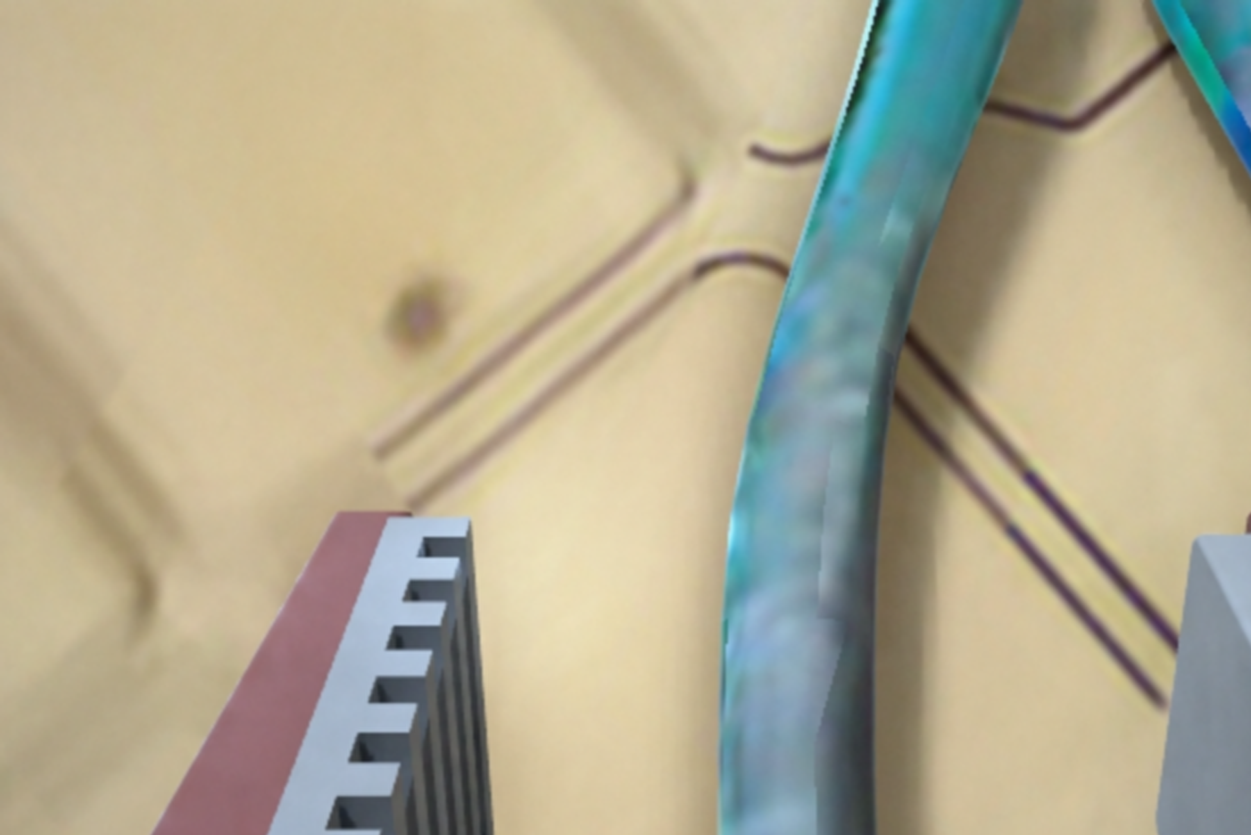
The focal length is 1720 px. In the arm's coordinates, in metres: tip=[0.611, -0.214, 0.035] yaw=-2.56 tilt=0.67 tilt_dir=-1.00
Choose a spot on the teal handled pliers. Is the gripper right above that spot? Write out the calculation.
Teal handled pliers: at (792, 597)
Spot straight below the gripper: (796, 731)
Gap right in the picture ≈ 0.000 m
Gap up in the picture ≈ 0.011 m
Picture right, in the arm's axes = (cos(yaw), sin(yaw)) = (cos(-2.56), sin(-2.56)) = (-0.836, -0.549)
Picture up, in the arm's axes = (-sin(yaw), cos(yaw)) = (0.549, -0.836)
Move = gap right * picture right + gap up * picture up = 0.000 * (-0.836, -0.549) + 0.011 * (0.549, -0.836) = (0.006, -0.009) m
Target = tip + move = (0.611, -0.214) + (0.006, -0.009) = (0.617, -0.223) m
Length of the move = sqrt(0.006^2 + (-0.009)^2) = 0.011 m
Lined up (within 0.02 m)? 0.011 < 0.02, so yes
